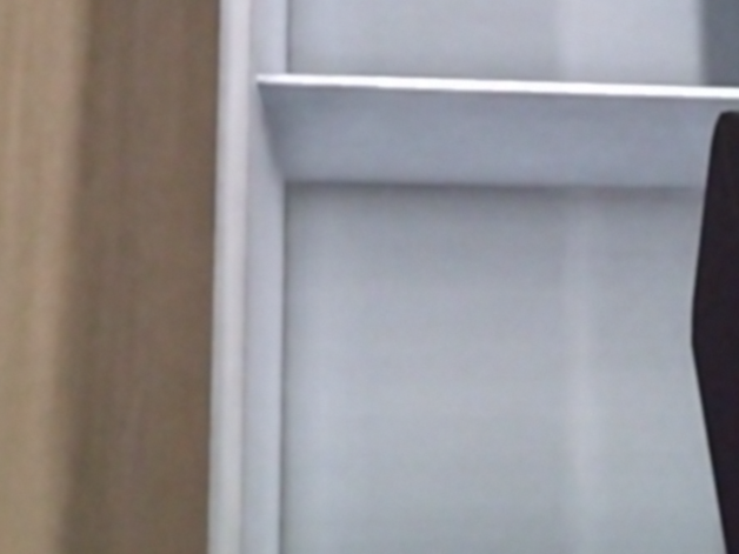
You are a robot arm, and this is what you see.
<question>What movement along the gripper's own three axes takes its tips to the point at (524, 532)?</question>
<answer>Should be 22 millimetres right, 92 millimetres down and 78 millimetres forward.</answer>
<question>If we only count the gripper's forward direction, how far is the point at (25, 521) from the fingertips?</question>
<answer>Estimated 79 millimetres.</answer>
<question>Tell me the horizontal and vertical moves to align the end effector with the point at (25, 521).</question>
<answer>Correction is 44 millimetres left and 91 millimetres down.</answer>
